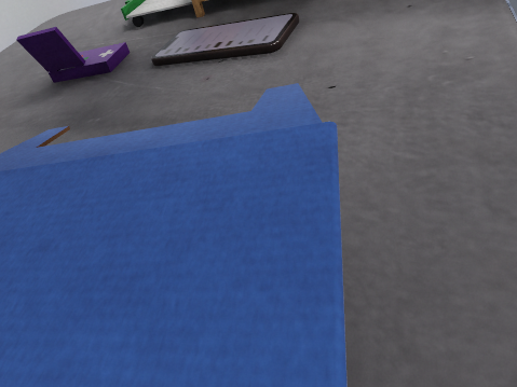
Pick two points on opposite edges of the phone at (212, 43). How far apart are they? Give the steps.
Actual size ≈ 15.8 cm
Opposite edges: (155, 53), (293, 31)
Size in the image = sqrt((293 - 155)^2 + (53 - 31)^2) = 140 px
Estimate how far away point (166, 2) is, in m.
0.606
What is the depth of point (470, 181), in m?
0.211
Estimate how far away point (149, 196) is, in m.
0.167
